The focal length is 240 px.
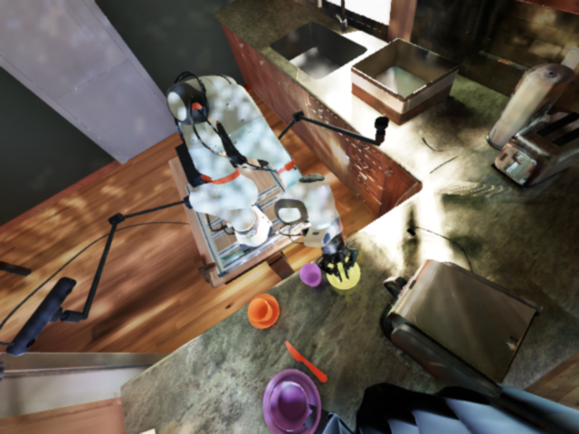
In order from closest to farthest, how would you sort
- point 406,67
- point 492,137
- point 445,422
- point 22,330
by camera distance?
point 22,330
point 445,422
point 492,137
point 406,67

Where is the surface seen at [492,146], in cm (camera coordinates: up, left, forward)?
(29.9, -86.6, 103.1)

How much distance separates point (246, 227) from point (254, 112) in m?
0.512

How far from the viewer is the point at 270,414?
761mm

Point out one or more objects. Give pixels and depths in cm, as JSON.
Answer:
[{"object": "paper towel roll", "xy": [532, 88], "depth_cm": 80.8}, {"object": "open rectangular box", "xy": [428, 76], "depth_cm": 127.6}, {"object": "silver coffee maker", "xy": [445, 341], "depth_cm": 46.4}, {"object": "toaster", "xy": [559, 144], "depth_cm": 78.1}, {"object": "purple cup", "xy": [312, 277], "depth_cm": 94.2}, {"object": "purple bowl", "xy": [290, 406], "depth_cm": 75.8}]

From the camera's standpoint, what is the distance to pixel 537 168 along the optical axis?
811mm

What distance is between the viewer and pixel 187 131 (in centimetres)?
73.0

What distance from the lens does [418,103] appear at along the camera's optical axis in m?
1.149

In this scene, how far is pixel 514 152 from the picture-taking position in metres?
0.858

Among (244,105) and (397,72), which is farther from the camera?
(397,72)

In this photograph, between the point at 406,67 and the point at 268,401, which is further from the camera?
the point at 406,67

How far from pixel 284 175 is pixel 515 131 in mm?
925

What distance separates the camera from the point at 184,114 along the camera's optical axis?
0.617m

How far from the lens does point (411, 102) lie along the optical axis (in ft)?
3.665

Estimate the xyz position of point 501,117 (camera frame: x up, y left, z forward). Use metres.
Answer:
(0.393, -0.842, 0.960)

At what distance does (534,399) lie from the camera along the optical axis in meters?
0.473

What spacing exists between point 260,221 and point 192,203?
31.5cm

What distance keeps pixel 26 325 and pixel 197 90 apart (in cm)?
66.3
